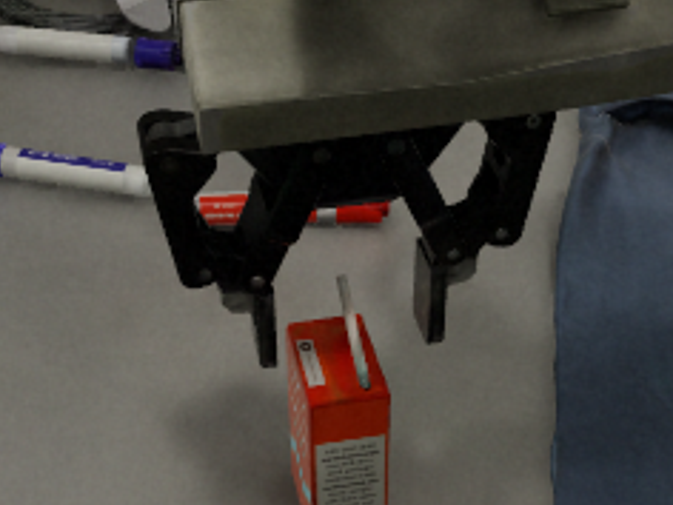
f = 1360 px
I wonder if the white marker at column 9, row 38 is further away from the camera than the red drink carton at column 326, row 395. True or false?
true
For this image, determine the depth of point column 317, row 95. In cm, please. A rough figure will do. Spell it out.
thirty-four centimetres
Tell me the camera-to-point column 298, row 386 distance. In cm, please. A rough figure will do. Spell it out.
fifty-three centimetres
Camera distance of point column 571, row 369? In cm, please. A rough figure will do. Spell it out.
sixty-five centimetres
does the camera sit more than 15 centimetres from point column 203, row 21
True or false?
true
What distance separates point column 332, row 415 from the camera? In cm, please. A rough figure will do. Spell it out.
fifty-one centimetres
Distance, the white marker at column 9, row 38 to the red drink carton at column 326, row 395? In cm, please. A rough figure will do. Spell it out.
forty-six centimetres
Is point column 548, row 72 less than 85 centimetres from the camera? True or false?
true
